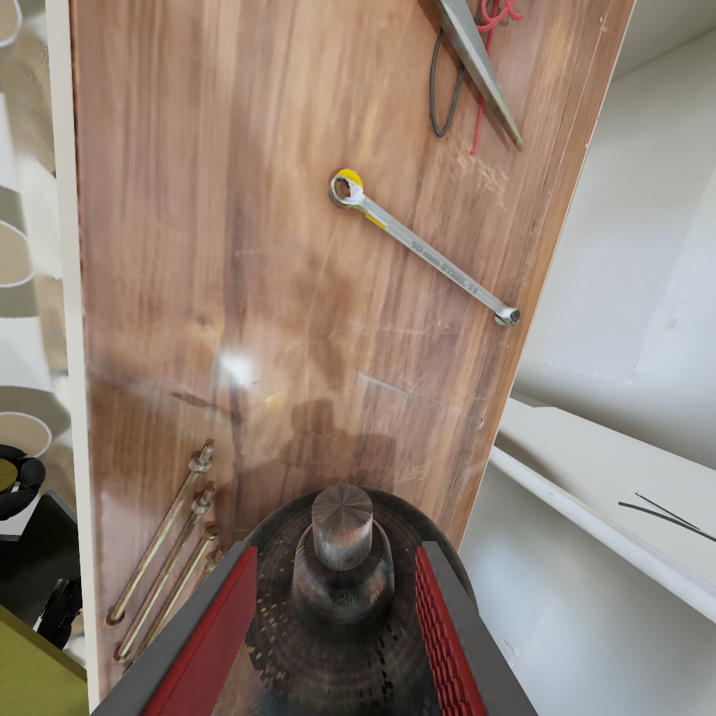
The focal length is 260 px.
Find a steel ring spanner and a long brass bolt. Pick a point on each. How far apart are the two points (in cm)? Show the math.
Steel ring spanner: at (375, 210), depth ≈ 14.4 cm
Long brass bolt: at (203, 462), depth ≈ 14.2 cm
Difference in the image plane ≈ 17.0 cm
Depth difference = 14.4 − 14.2 = 0.2 cm
Distance = √(difference in the image plane² + depth difference²) = √(17.0² + 0.2²) = 17.0 cm
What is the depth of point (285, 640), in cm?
10.6
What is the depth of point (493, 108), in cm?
15.7
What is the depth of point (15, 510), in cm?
38.1
